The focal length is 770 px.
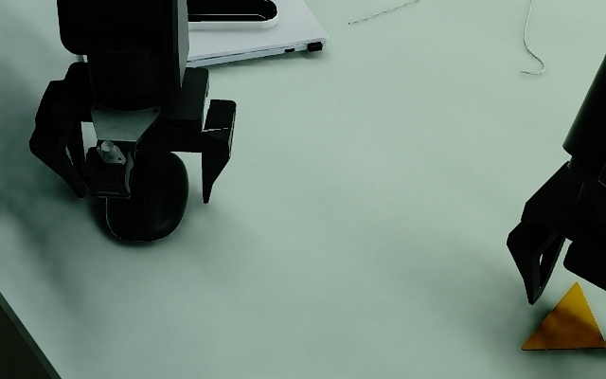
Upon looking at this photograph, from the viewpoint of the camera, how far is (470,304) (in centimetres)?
55.7

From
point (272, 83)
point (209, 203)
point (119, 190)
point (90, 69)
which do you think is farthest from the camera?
point (272, 83)

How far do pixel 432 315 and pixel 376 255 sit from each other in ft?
0.220

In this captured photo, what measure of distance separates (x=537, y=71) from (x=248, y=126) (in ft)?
1.024

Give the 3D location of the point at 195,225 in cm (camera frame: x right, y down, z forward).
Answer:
(-8.4, 2.8, 60.6)

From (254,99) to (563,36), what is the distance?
1.193ft

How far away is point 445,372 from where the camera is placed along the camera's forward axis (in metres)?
0.512

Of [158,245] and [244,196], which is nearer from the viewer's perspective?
[158,245]

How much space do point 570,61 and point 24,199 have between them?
0.561 m

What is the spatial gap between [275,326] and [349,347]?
0.176 ft

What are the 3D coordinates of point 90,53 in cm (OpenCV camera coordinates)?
(-13.7, -8.7, 49.8)

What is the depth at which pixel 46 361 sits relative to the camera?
20.13 inches

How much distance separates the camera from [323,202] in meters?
0.633

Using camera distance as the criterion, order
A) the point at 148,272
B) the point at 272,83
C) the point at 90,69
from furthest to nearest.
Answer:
1. the point at 272,83
2. the point at 148,272
3. the point at 90,69

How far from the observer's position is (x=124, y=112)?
1.723 feet

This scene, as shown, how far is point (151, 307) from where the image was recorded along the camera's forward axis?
542 millimetres

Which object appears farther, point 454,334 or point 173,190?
point 173,190

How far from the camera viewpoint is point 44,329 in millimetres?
524

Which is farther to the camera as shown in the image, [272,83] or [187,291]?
[272,83]

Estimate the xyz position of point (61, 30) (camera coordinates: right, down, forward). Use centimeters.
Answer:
(-15.4, -10.1, 49.1)

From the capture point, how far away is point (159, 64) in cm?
50.4

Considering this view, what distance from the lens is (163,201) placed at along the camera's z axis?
0.587 meters

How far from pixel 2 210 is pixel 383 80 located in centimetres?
37.9
